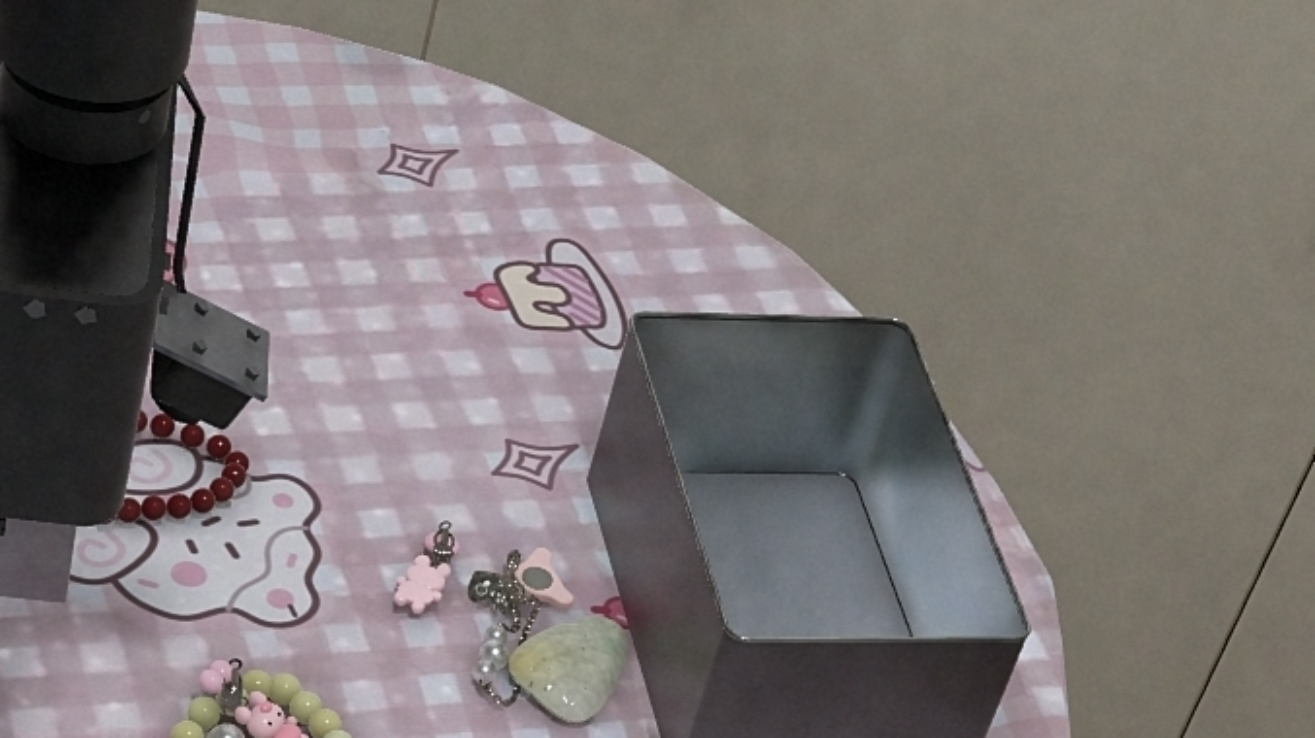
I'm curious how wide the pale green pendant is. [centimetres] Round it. 3 cm
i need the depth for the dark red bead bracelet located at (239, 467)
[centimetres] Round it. 108 cm
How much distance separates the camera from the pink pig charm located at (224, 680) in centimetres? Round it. 100 cm
